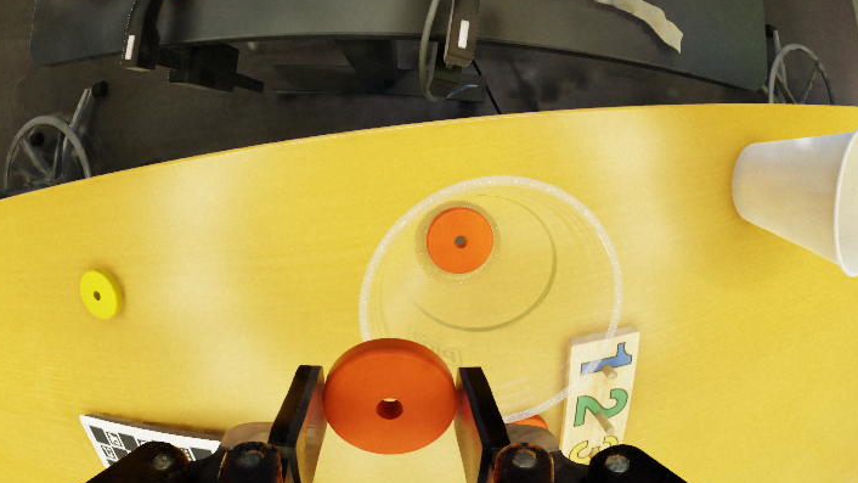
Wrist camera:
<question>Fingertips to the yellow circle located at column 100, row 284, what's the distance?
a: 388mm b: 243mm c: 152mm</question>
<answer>b: 243mm</answer>
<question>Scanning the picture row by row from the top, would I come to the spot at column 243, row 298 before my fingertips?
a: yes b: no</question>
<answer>a: yes</answer>
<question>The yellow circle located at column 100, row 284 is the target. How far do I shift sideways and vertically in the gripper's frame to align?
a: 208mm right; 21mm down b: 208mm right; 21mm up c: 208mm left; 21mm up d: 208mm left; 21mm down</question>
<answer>d: 208mm left; 21mm down</answer>
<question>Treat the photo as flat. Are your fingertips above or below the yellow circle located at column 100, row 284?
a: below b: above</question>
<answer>a: below</answer>
